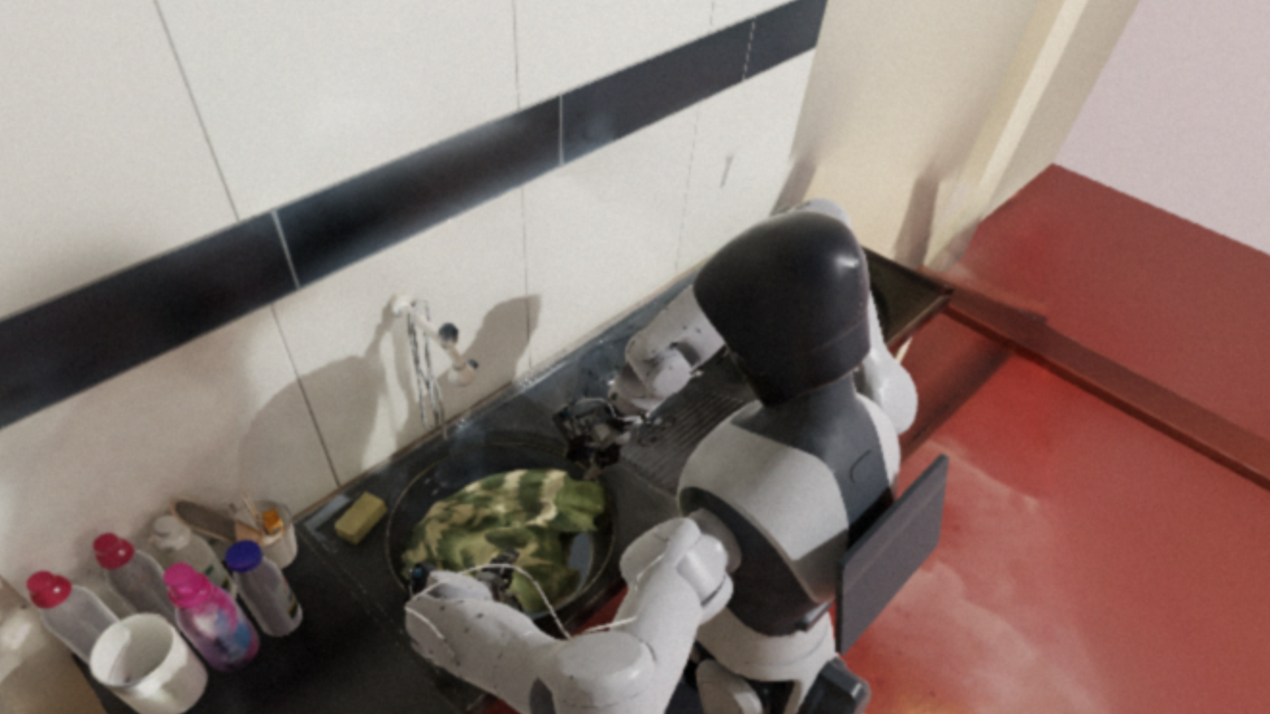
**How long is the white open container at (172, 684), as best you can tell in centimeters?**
Around 16.9cm

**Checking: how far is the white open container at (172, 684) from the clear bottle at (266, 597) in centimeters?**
Around 17.0cm

